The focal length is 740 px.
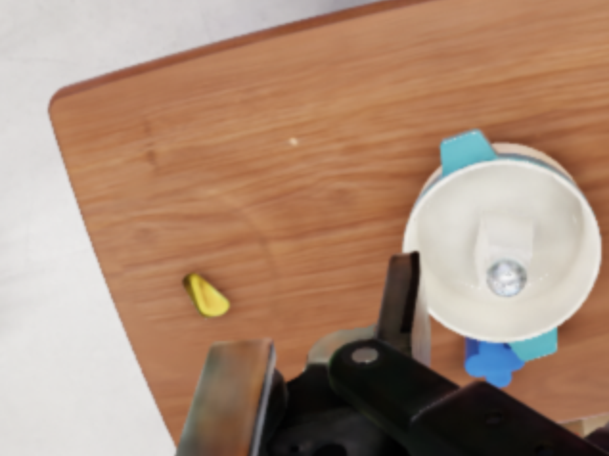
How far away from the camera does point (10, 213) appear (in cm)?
151.5

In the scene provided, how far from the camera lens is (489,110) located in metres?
0.478

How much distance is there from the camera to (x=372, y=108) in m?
0.496

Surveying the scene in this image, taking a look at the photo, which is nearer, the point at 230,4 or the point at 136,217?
the point at 136,217

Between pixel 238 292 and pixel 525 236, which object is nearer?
pixel 525 236

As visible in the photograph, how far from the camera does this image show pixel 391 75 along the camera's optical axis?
0.485 m

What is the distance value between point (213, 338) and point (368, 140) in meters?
0.207

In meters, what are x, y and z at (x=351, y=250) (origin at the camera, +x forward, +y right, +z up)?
(0.536, 0.034, -0.016)

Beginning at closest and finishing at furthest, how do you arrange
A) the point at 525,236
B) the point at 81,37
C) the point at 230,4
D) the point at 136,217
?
1. the point at 525,236
2. the point at 136,217
3. the point at 230,4
4. the point at 81,37

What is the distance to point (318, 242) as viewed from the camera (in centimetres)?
54.0

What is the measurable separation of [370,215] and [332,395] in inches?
16.16

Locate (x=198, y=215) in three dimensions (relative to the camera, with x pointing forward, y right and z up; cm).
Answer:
(55.4, -8.0, 0.9)

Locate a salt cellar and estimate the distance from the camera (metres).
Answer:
[510, 253], 0.447 metres

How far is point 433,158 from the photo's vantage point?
0.498 meters

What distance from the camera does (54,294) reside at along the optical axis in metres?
1.565

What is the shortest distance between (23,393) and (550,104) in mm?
1580

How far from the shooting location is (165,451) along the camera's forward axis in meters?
1.666

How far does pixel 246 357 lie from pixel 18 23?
1.419m
